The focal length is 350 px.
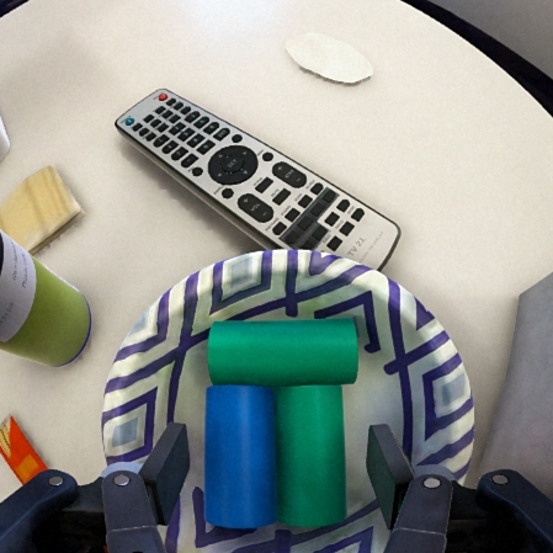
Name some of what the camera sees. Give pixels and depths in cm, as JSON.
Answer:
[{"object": "blue cylinder", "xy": [232, 415], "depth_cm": 12.9}, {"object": "green cylinder", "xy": [246, 357], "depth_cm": 13.4}, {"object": "remote control", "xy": [182, 131], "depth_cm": 20.4}]

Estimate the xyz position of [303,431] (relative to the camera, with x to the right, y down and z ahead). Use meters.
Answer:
(0.010, 0.060, 0.127)

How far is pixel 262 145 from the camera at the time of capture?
0.637 feet

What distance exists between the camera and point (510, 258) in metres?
0.180

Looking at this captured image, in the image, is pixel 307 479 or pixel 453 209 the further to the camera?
pixel 453 209

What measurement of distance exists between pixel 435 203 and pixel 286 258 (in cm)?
11.2

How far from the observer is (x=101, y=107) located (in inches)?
9.79

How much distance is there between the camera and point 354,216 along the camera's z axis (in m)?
0.171

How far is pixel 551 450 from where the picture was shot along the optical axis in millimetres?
93

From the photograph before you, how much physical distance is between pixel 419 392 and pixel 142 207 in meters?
0.187

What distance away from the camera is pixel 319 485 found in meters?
0.118

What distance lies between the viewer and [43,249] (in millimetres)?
200

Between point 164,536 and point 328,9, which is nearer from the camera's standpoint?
point 164,536

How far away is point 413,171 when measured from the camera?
0.677 ft

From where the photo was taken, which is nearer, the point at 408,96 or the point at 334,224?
the point at 334,224

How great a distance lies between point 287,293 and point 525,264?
150 millimetres

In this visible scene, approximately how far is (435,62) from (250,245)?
0.244 m

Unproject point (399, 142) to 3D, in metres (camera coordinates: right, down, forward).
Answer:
(0.085, -0.090, 0.216)
